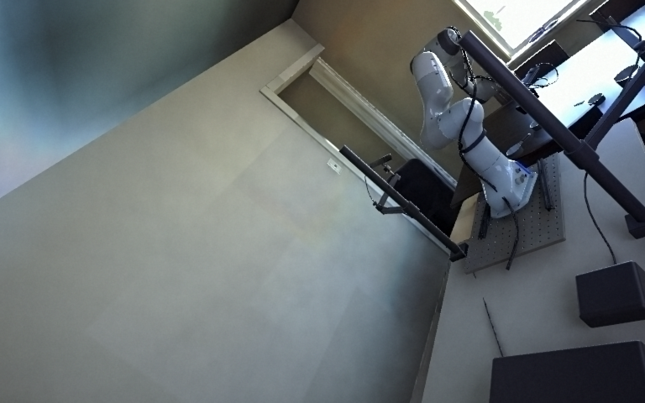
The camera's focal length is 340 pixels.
Is pixel [581, 191] more remote from the camera than pixel [264, 374]? Write 1 for yes and 0 for no. Answer: 0
Is pixel [263, 131] more remote from the camera than pixel [389, 60]? Write 1 for yes and 0 for no. Answer: 0
Is pixel [523, 269] more remote from the camera than pixel [192, 274]? Write 1 for yes and 0 for no. Answer: 0
How far does the camera sit from pixel [197, 122]? I need it in metres. Roughly is fine. Leave out the unit. Answer: 2.2
